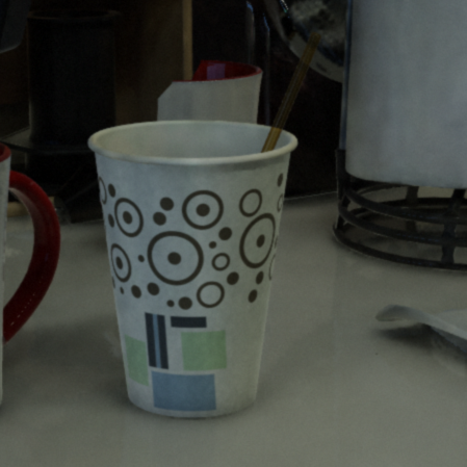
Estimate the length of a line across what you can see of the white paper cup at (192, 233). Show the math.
True span ≈ 13.5 cm
Endpoints: (192, 120), (192, 416)
Span in pixels = 416 - 120 = 296 px
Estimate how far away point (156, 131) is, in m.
0.64
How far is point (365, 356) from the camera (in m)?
0.68
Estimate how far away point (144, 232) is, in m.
0.58
